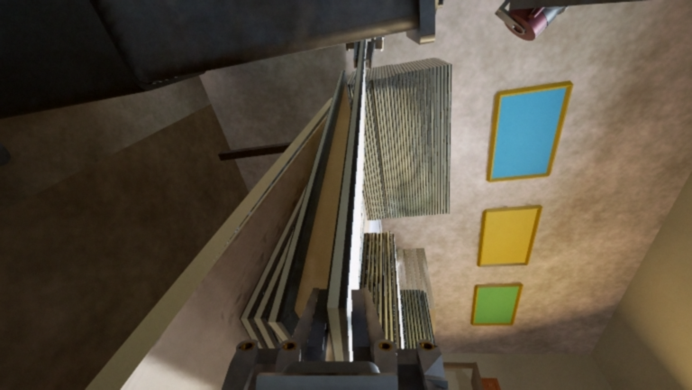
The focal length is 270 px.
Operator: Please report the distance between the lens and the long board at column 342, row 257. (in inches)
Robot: 6.2 in
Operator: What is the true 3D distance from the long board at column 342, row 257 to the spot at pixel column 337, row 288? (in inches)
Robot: 0.8 in
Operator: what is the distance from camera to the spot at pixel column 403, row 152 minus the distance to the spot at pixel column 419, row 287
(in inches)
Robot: -26.6 in
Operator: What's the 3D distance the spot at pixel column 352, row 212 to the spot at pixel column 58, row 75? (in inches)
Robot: 16.1 in
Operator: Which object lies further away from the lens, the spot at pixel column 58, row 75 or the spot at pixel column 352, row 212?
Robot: the spot at pixel column 58, row 75
